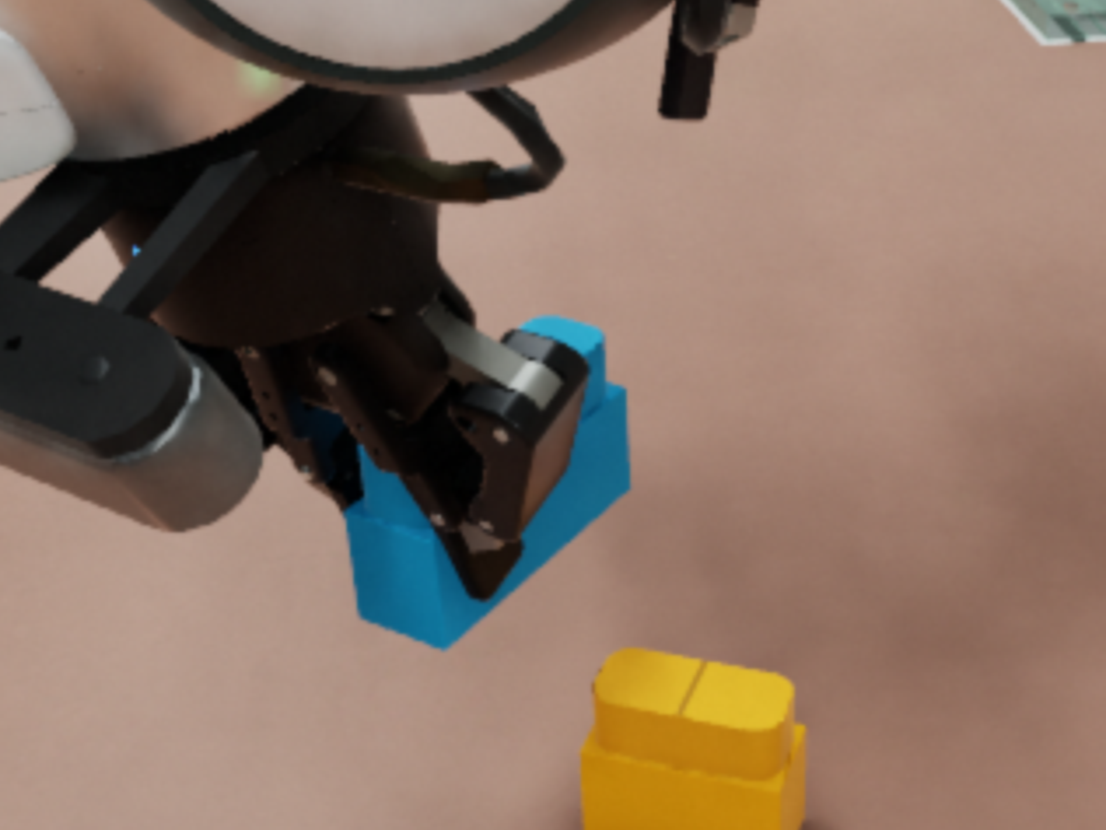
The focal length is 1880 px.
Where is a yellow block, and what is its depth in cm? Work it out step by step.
Pixel: (708, 782)
Edges: (585, 742), (804, 783)
Apparent size = √((804 − 585)² + (783 − 742)²) = 223 px
True size ≈ 6.8 cm
Distance from the camera = focal length × true size / apparent size = 1880 × 6.8 / 223 = 57.3 cm
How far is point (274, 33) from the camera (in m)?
0.245
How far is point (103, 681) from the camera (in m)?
0.655
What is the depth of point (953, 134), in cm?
106.9
